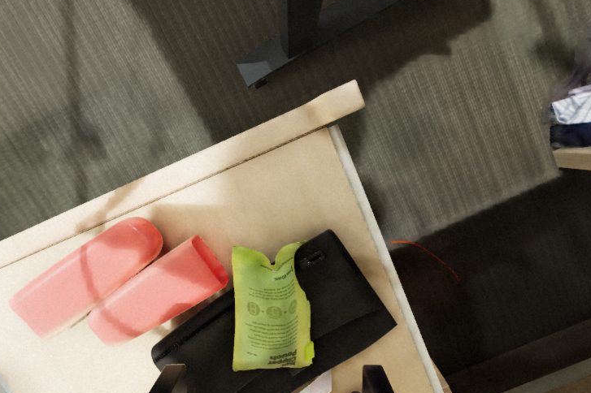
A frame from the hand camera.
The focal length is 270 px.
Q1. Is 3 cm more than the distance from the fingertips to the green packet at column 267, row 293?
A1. No.

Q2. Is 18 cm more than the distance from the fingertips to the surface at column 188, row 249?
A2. Yes.

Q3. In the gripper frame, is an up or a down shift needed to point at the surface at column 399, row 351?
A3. Down.

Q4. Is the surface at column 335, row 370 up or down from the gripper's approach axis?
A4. Down.

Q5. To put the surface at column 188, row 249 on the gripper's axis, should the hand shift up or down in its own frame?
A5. Up.

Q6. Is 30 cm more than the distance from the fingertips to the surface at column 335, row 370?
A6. Yes.

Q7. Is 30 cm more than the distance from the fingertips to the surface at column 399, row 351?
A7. Yes.

